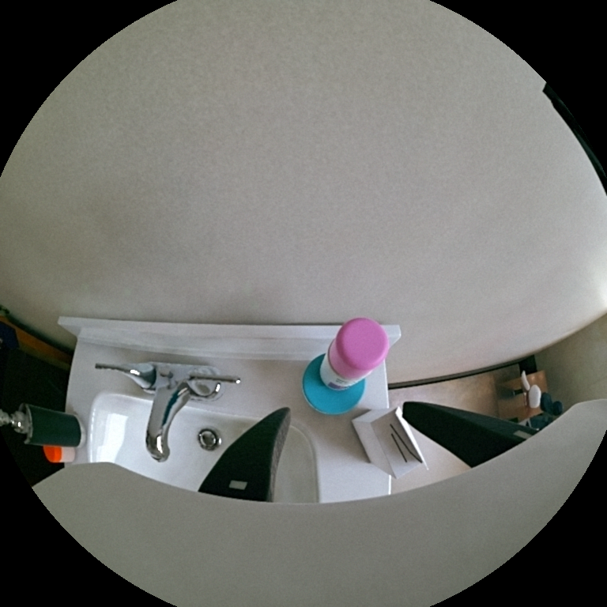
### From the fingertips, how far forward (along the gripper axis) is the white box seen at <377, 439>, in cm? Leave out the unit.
6.1

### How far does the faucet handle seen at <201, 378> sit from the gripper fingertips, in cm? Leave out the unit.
17.5

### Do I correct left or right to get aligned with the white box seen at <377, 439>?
right

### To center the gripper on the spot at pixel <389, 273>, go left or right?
right

